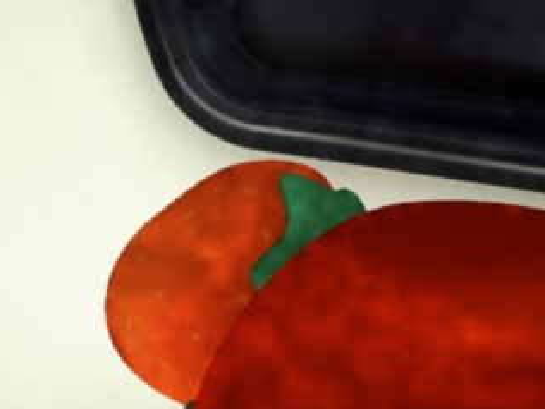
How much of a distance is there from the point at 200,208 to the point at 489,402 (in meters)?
0.08

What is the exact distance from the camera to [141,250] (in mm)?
189

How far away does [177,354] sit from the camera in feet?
0.59

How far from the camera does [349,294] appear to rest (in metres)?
0.13

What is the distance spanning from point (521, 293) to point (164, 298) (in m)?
0.07

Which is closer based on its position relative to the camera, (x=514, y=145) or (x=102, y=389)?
(x=514, y=145)

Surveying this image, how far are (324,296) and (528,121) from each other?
167 millimetres

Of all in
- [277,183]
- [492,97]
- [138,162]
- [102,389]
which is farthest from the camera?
[102,389]

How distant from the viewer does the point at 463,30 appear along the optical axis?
11.34 inches

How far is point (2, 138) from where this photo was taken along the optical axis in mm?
328

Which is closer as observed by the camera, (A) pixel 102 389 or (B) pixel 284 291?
(B) pixel 284 291

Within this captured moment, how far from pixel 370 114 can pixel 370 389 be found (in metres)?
0.17

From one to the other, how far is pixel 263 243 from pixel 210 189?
0.02 m

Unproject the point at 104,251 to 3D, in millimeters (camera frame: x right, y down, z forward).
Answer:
(-54, 15, 330)

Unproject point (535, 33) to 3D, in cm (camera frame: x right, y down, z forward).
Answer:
(7.1, -4.6, 28.4)

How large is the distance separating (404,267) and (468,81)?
0.549 ft

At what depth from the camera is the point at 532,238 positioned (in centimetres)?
14.7

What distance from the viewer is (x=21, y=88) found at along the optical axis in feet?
1.06

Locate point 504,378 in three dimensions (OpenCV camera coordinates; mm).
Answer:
(26, 20, 117)

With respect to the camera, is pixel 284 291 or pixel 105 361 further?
pixel 105 361

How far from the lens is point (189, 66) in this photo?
0.28m

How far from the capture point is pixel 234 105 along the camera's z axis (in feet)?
0.92

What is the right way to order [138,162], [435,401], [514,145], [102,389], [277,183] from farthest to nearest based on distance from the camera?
[102,389] → [138,162] → [514,145] → [277,183] → [435,401]
